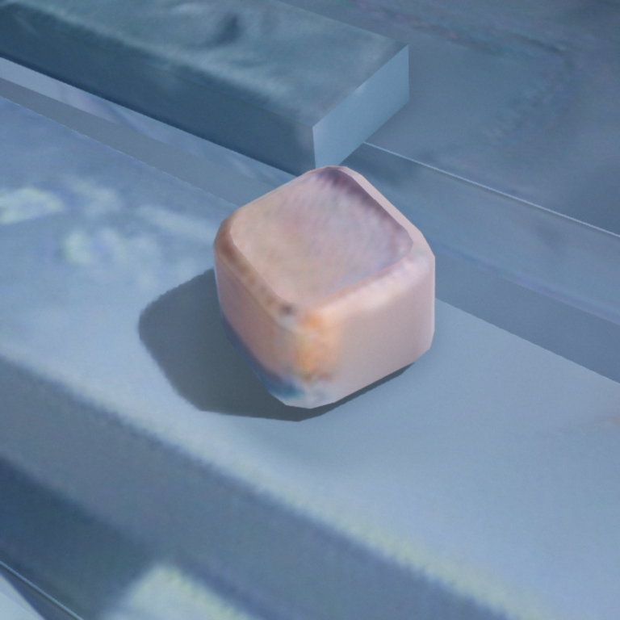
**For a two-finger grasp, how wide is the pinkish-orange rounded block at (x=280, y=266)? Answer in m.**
0.056 metres

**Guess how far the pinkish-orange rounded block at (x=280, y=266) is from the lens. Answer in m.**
0.319 metres

